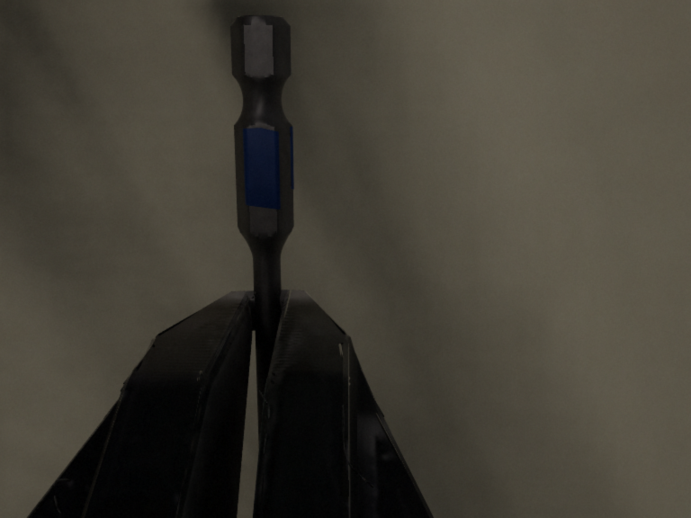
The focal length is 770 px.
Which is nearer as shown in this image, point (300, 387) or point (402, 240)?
point (300, 387)

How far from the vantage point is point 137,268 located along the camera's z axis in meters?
0.184

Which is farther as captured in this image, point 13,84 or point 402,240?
point 402,240

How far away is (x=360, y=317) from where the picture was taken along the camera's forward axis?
195 millimetres

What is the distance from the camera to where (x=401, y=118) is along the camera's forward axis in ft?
0.630

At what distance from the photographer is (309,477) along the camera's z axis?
0.202 feet

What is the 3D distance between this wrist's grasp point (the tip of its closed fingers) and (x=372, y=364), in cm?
9.8

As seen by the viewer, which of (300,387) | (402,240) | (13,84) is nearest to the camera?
(300,387)

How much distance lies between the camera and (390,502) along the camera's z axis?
67 millimetres

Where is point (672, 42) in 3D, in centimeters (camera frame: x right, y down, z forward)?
(8.7, -5.7, 20.4)

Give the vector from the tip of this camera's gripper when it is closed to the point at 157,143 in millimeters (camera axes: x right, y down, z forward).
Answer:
(-35, -33, 80)

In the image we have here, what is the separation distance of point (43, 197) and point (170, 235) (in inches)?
1.18

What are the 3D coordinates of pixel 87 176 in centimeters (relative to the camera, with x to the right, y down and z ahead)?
(-6.0, -1.9, 18.0)

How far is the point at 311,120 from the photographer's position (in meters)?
0.188

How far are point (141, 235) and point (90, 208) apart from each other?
0.043 feet

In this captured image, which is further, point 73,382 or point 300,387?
point 73,382

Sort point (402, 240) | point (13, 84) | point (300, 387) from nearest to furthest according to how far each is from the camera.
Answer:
point (300, 387) → point (13, 84) → point (402, 240)

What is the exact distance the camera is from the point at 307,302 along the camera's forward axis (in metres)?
0.094

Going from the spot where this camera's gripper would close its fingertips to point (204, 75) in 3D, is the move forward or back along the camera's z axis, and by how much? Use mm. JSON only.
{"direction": "forward", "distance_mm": 81}

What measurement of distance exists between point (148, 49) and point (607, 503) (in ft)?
0.557

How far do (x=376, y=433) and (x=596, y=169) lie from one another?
5.89 inches

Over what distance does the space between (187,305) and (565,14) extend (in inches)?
4.76

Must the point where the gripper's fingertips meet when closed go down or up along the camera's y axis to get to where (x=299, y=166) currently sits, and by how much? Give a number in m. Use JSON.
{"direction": "up", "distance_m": 0.029}

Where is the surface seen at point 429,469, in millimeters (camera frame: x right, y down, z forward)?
(22, 55, 202)

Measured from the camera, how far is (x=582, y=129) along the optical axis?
0.201 metres

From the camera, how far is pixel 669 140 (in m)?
0.206

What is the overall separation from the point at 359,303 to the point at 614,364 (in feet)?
0.240
